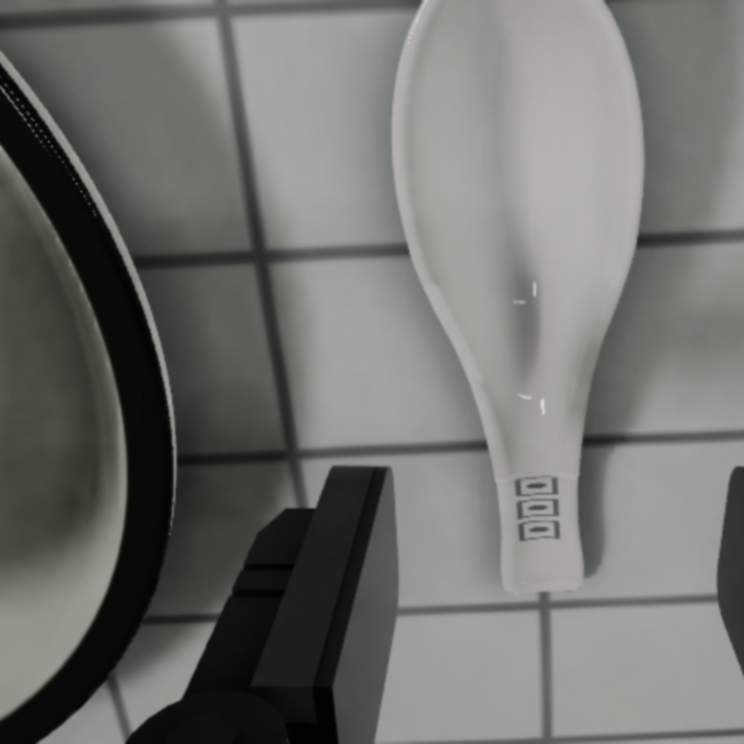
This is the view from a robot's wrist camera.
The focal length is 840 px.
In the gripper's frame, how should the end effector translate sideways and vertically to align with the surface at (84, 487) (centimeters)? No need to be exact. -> Shift 8 centimeters to the left and 2 centimeters down.
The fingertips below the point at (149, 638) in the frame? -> No.
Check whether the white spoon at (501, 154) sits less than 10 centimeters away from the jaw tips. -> Yes.
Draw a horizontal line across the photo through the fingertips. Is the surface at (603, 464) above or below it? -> In the photo, the surface at (603, 464) is above the fingertips.
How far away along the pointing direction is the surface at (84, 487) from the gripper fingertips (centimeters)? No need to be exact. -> 5 centimeters from the fingertips.
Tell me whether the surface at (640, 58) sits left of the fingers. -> No.
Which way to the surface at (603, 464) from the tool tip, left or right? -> Pretty sure it's right.
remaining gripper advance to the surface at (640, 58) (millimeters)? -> 59 millimeters or so.
